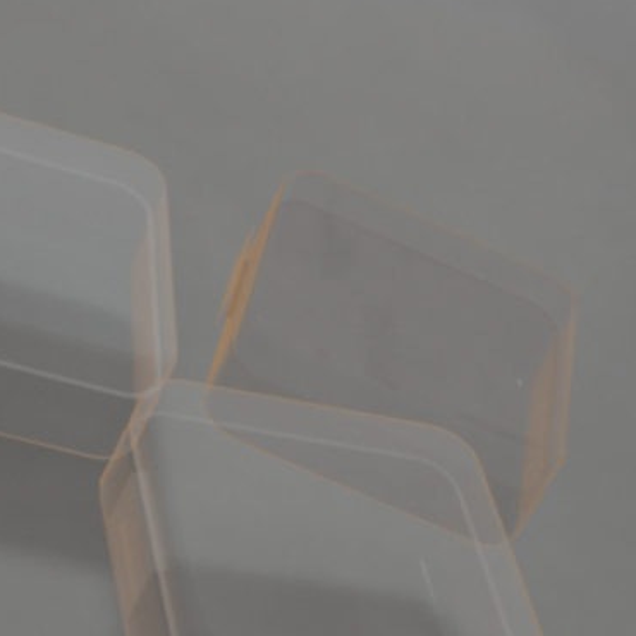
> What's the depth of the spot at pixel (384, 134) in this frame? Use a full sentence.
From the lens, the spot at pixel (384, 134) is about 44.0cm away.
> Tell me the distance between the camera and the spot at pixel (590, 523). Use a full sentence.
Seen from the camera, the spot at pixel (590, 523) lies at a depth of 37.1cm.
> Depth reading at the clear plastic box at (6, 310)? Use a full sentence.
The depth at the clear plastic box at (6, 310) is 31.7cm.
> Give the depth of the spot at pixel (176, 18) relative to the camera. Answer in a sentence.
The distance from the camera to the spot at pixel (176, 18) comes out to 44.2cm.
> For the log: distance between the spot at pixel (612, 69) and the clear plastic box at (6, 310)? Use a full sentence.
The direct distance between the spot at pixel (612, 69) and the clear plastic box at (6, 310) works out to 22.0cm.
